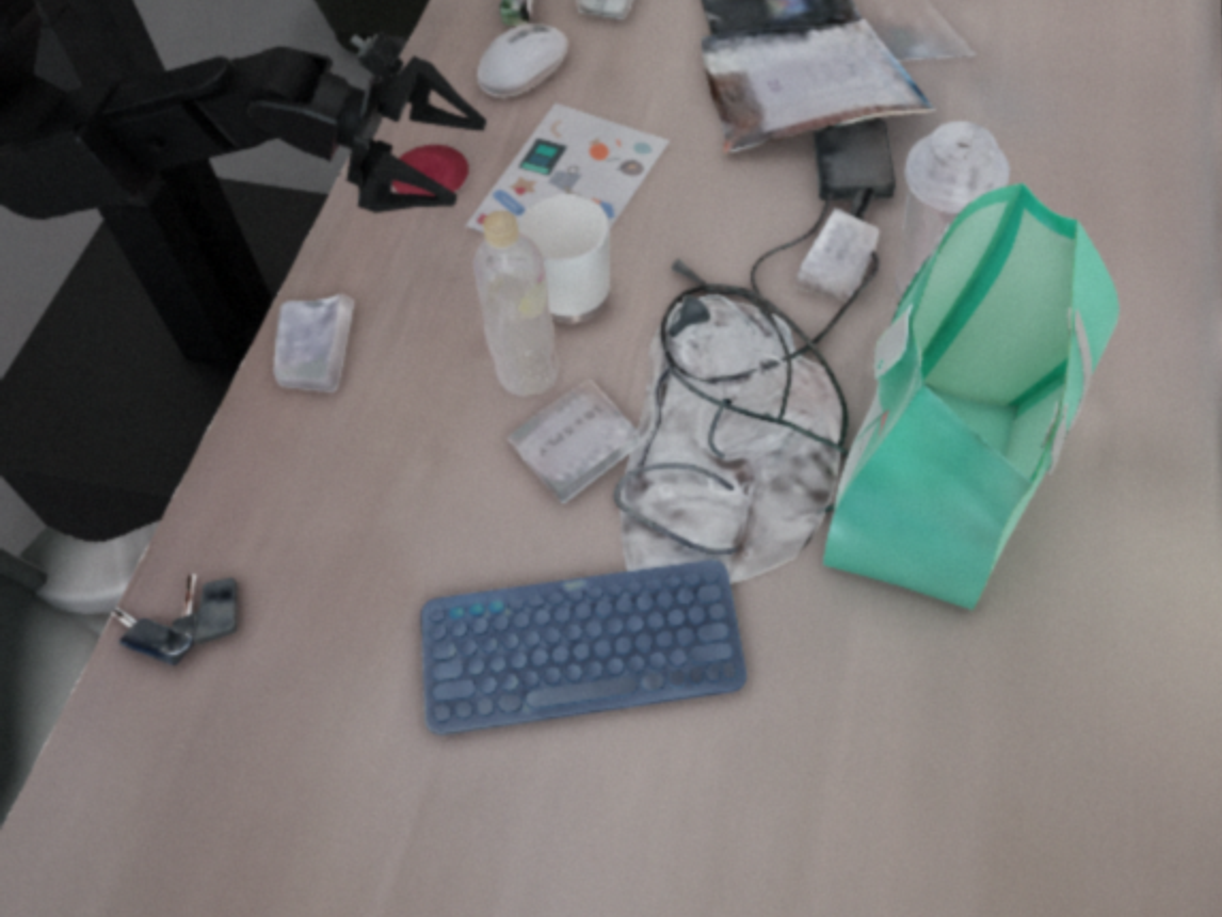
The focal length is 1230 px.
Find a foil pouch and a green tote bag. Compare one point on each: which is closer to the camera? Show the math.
Foil pouch: pixel (837, 60), depth ≈ 145.2 cm
Green tote bag: pixel (1024, 376), depth ≈ 116.0 cm
Depths: 116.0 < 145.2
Answer: green tote bag
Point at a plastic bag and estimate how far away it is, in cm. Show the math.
Position in the image: (775, 493)
Edge pixels: (646, 471), (814, 534)
Apparent size = √((814 − 646)² + (534 − 471)²) = 179 px
Physical size ≈ 17.0 cm
Distance from the camera = focal length × physical size / apparent size = 1230 × 17.0 / 179 = 116.8 cm
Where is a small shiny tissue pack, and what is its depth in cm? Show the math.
Position in the image: (308, 363)
Edge pixels: (277, 336), (345, 344)
Apparent size = √((345 − 277)² + (344 − 336)²) = 68 px
Physical size ≈ 6.7 cm
Distance from the camera = focal length × physical size / apparent size = 1230 × 6.7 / 68 = 121.2 cm
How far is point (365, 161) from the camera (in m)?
1.16
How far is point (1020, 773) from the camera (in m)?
1.00
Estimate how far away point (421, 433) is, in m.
1.20
